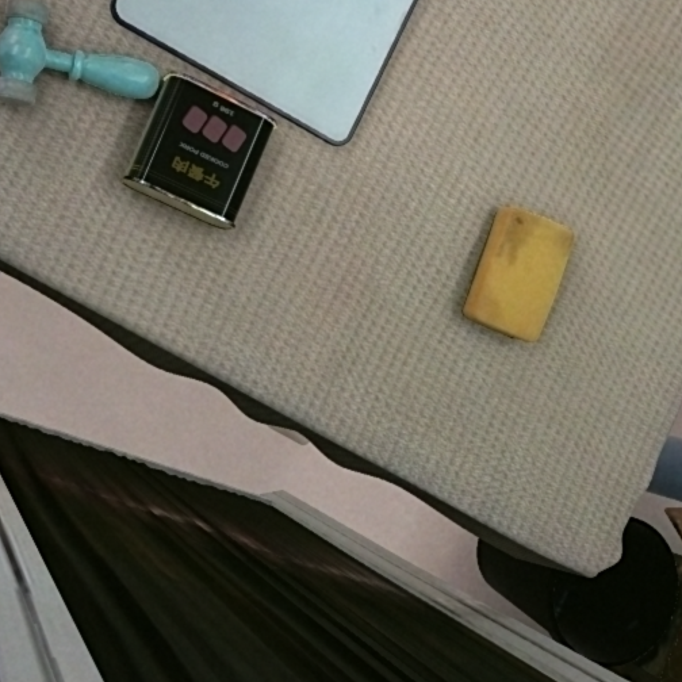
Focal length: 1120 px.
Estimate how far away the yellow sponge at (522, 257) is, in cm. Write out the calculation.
Actual size ≈ 10.9 cm
Edges: (498, 332), (537, 215)
Size in the image = √((537 − 498)² + (332 − 215)²) = 123 px
Depth = focal length × actual size / size in the image = 1120 × 10.9 / 123 = 99.3 cm
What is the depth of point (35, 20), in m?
0.841
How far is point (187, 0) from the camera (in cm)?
90.7
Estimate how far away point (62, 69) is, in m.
0.859
